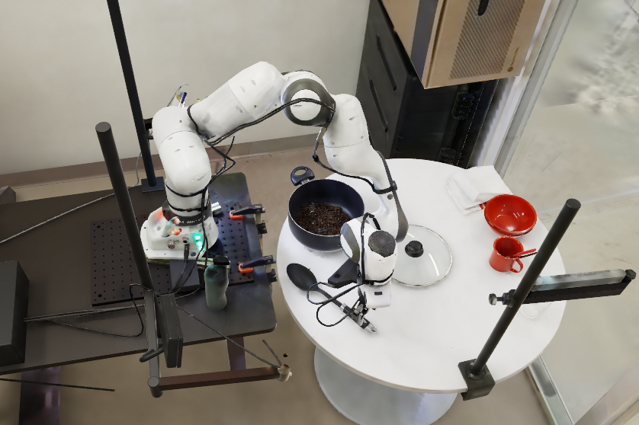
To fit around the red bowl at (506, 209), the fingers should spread 0.16 meters.
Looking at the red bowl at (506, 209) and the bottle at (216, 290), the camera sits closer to the bottle.
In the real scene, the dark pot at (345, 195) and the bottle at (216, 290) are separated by 0.67 meters, point to point.
